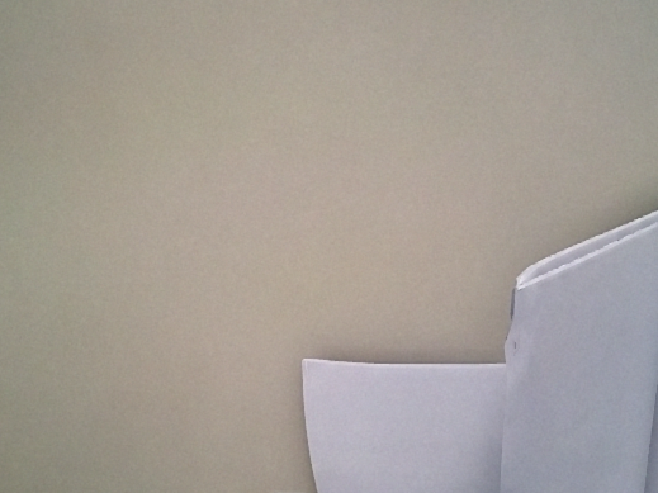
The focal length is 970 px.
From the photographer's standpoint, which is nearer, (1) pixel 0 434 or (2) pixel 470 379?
(2) pixel 470 379

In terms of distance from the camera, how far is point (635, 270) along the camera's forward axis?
0.472 ft

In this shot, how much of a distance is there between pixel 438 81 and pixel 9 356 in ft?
0.452

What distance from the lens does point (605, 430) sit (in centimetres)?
14.5

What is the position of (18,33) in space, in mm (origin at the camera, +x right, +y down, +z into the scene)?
(-70, -48, 221)

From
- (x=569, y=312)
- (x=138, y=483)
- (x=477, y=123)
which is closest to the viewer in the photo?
(x=569, y=312)

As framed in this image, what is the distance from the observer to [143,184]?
216mm

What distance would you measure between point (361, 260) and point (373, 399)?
29 mm

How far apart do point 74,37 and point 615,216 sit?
0.122 m

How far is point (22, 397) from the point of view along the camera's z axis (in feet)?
0.825

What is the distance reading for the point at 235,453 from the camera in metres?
0.224

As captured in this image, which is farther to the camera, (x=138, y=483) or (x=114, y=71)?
(x=138, y=483)

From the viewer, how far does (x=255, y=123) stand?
0.653 feet

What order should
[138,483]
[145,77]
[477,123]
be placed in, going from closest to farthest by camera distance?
[477,123] < [145,77] < [138,483]

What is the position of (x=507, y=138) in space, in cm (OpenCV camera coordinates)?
(3.2, -1.9, 17.6)

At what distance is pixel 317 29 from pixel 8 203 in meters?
0.095

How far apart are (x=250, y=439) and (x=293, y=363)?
24mm

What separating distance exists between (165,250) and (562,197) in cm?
9.0

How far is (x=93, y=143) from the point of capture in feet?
0.720

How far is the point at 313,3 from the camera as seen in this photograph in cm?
18.7

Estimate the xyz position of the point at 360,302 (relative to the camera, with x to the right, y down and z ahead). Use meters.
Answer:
(0.007, 0.011, 0.199)

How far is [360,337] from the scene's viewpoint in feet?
0.659

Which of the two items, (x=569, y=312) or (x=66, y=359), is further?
(x=66, y=359)
